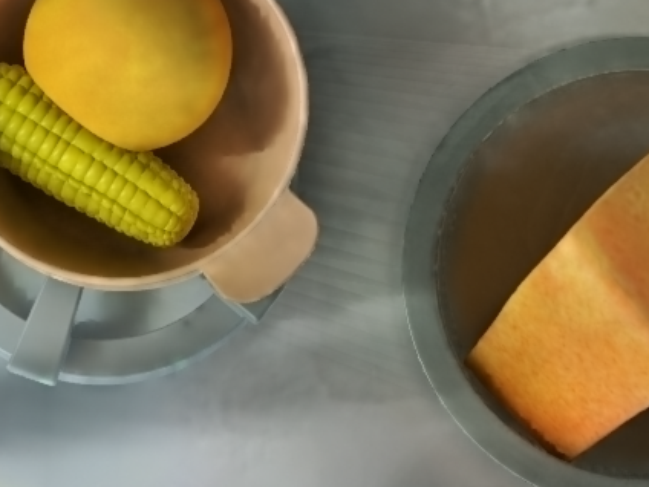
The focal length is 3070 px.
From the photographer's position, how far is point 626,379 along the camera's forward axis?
0.98 metres

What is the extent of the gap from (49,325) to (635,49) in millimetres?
224

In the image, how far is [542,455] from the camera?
102.6 centimetres

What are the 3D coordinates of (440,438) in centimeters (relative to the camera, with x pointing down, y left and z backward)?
(6.5, -3.9, -102.9)

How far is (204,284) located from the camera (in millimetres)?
1038

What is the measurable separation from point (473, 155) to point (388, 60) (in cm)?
4.5

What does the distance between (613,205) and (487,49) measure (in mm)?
98

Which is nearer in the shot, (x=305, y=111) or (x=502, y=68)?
(x=305, y=111)

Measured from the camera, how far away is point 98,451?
1026 mm

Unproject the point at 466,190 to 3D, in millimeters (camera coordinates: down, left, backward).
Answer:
(-18, -49, -1062)

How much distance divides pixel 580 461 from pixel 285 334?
0.362 feet

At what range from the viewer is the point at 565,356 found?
1000 mm

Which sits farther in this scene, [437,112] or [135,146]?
[437,112]

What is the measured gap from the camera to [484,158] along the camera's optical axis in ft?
3.48

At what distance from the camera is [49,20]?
3.169ft

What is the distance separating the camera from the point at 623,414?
3.263ft
